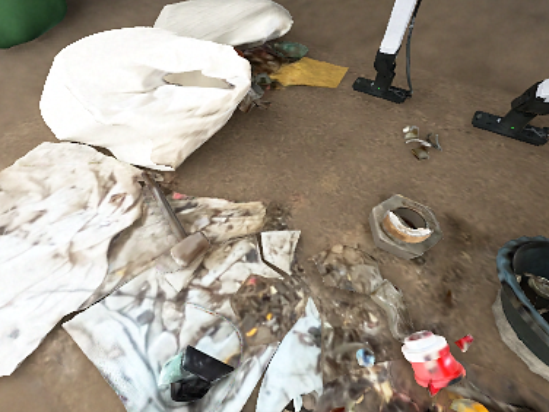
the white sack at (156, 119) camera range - 63.0 centimetres
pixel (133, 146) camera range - 73.5 centimetres
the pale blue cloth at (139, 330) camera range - 51.4 centimetres
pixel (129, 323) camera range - 52.3 centimetres
